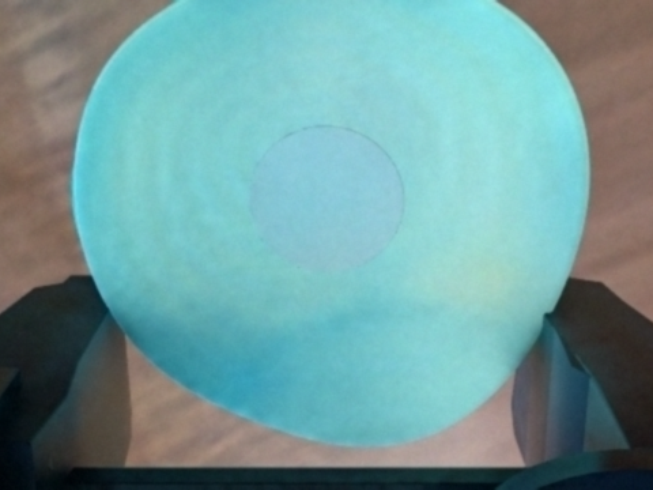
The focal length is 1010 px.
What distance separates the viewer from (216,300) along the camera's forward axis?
12.2 cm

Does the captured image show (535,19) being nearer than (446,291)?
No

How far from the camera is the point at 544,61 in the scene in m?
0.11

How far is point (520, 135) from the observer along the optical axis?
0.11 metres

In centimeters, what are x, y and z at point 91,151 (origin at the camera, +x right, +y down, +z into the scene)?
(-2.7, -1.1, 11.5)

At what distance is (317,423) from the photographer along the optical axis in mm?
128

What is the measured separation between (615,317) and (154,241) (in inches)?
2.17

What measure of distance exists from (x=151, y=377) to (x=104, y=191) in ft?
0.32

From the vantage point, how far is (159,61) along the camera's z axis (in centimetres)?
11.1

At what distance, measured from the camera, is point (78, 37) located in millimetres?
186

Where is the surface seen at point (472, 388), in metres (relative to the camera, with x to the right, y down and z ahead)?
(0.018, 0.018, 0.125)

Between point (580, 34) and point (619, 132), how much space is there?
0.02m

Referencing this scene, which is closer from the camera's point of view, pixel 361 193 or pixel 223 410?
pixel 361 193

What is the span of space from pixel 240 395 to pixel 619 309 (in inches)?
1.88

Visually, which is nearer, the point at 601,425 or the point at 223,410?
the point at 601,425

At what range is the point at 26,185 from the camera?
0.638 feet

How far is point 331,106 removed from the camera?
112 millimetres
